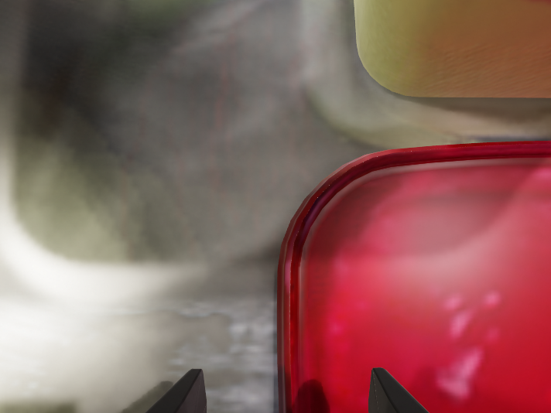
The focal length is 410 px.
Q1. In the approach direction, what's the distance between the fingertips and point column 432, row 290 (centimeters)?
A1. 3.9 centimeters

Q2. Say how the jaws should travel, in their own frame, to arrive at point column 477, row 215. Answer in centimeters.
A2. right by 6.8 centimeters, then up by 2.5 centimeters, then forward by 5.5 centimeters

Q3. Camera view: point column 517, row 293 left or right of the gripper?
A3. right

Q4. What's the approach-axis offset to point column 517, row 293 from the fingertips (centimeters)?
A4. 3.9 centimeters

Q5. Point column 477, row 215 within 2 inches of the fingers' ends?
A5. no

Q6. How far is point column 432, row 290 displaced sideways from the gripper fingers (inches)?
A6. right by 1.9 inches

